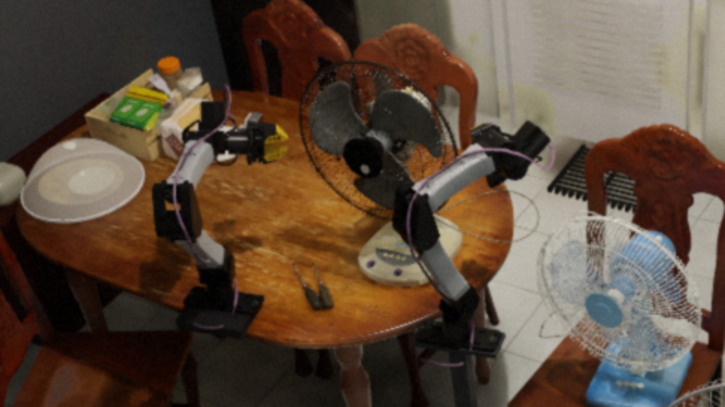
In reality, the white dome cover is 0.3 m wide.
